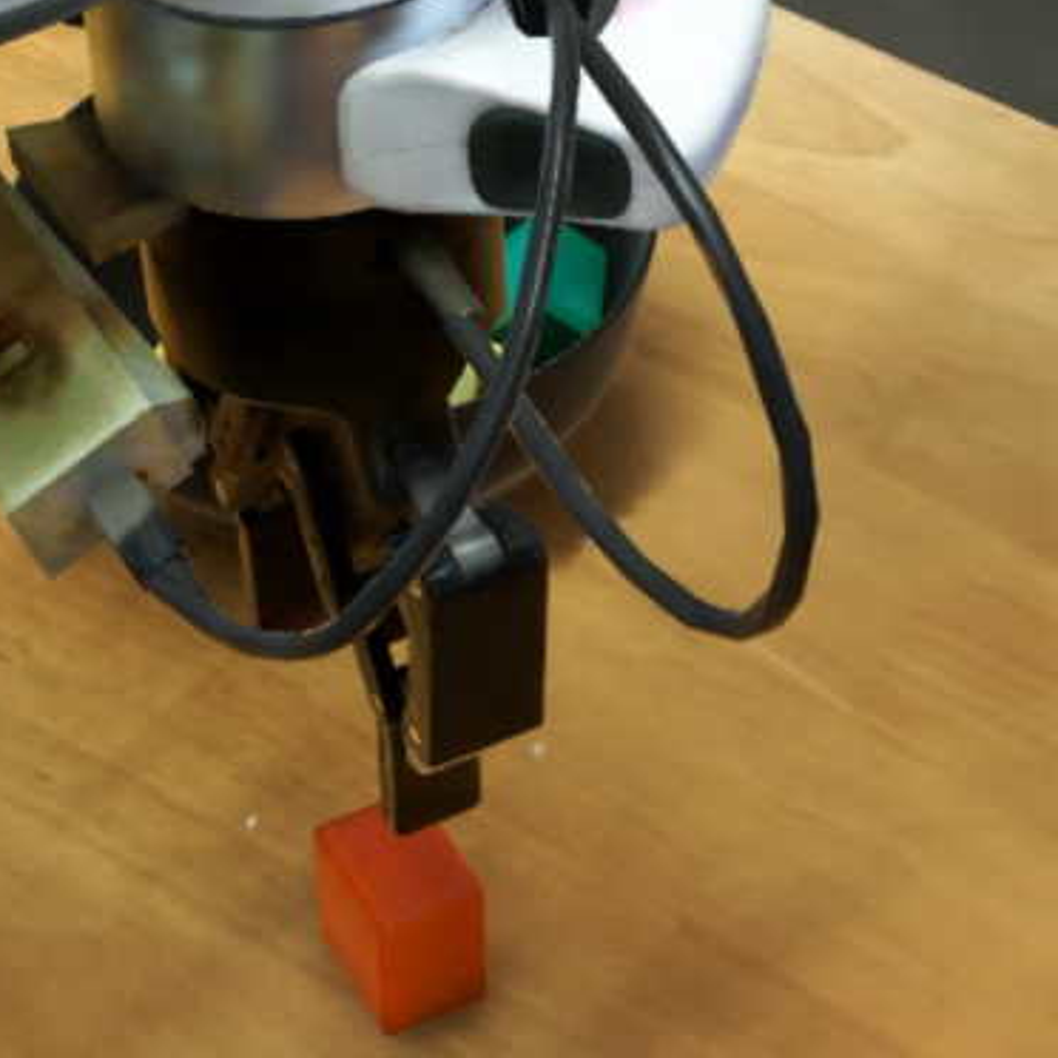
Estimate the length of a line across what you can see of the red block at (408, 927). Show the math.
Actual size ~ 5.2 cm
Edge pixels: (360, 808), (443, 1014)
Apparent size = sqrt((443 - 360)**2 + (1014 - 808)**2) = 222 px
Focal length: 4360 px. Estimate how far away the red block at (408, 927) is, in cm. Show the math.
Depth = focal length * actual size / apparent size = 4360 * 5.2 / 222 = 102.1 cm
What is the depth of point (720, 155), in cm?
82.3
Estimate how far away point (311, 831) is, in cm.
106.4
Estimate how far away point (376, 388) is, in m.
0.87
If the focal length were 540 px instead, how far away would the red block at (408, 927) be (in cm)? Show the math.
Depth = focal length * actual size / apparent size = 540 * 5.2 / 222 = 12.6 cm
